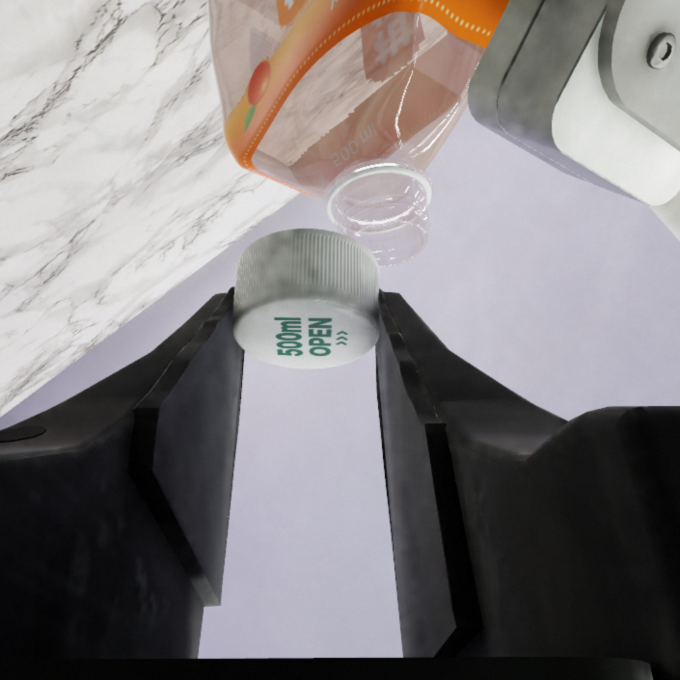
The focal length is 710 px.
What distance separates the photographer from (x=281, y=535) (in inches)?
31.56

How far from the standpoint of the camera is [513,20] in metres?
0.128

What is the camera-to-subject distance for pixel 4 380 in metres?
0.745

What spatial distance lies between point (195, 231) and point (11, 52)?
1.116 feet

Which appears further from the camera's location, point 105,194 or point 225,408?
point 105,194

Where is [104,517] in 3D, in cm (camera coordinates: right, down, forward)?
(-2.5, 1.9, 7.5)

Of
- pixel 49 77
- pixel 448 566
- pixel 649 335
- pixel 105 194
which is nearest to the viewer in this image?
pixel 448 566

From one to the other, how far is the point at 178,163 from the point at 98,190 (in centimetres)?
7.4

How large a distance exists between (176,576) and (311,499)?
710 mm

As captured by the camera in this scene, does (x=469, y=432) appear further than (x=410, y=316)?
No

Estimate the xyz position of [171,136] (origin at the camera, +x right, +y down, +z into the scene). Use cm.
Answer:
(-13.2, -15.9, 55.5)

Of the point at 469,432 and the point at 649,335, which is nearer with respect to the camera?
the point at 469,432

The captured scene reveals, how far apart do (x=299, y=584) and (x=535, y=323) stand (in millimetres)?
391

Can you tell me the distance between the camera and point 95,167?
0.527 meters

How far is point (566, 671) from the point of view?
29 millimetres

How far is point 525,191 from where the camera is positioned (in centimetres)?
80.4

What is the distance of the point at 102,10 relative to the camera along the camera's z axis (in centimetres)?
40.5

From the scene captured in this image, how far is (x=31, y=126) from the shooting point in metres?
0.449

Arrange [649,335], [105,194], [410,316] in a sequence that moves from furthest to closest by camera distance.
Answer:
1. [649,335]
2. [105,194]
3. [410,316]

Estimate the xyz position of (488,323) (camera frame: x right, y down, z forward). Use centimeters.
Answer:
(16.5, -1.8, 79.4)

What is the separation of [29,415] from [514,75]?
85.2cm

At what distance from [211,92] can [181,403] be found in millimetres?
489

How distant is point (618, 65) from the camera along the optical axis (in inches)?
4.54
